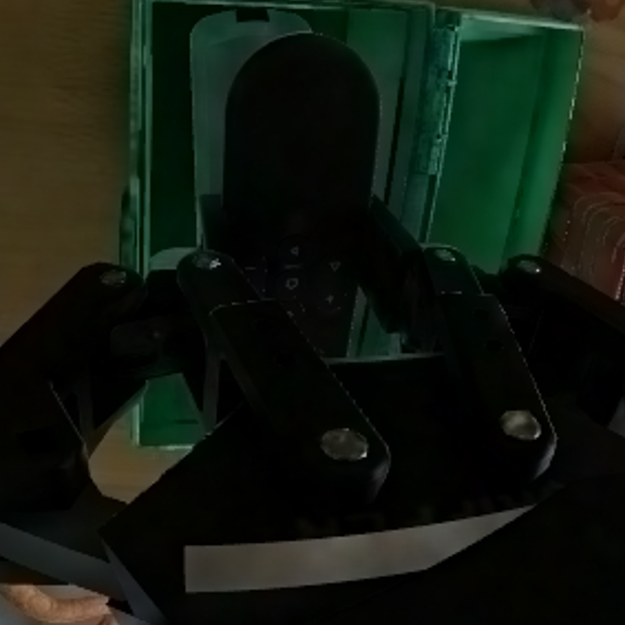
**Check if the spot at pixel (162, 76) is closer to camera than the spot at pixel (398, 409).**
no

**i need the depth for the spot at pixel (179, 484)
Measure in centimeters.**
~7.7 cm

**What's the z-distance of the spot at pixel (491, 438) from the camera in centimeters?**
~8.0 cm

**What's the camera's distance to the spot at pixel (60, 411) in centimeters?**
~7.9 cm

